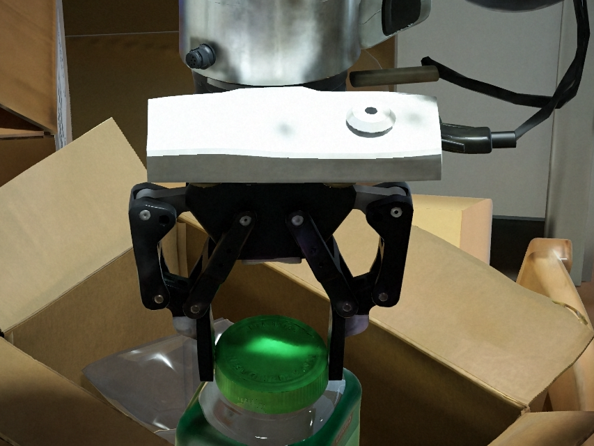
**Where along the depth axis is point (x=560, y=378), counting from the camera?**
roughly 1.80 metres

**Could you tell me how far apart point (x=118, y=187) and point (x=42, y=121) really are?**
roughly 0.09 metres

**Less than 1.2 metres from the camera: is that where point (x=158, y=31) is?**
no

